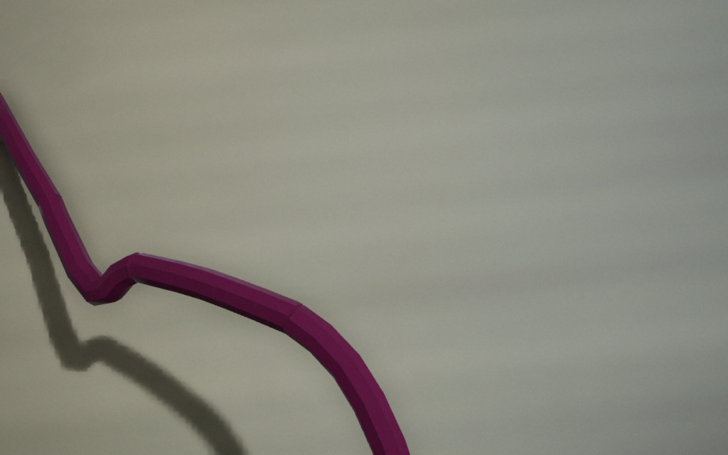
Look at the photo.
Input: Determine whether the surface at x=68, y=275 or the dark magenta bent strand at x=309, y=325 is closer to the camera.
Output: The dark magenta bent strand at x=309, y=325.
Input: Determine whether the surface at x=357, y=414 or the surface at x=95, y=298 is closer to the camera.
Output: The surface at x=357, y=414.
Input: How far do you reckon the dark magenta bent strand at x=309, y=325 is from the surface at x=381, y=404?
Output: About 14 mm.
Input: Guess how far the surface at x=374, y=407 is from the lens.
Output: About 98 mm.
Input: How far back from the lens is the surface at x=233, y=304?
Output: About 107 mm.
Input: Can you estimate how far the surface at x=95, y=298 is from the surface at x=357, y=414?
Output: About 47 mm.
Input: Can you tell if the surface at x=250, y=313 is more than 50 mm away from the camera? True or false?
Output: True.
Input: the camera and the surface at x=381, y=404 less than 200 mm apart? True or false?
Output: True.
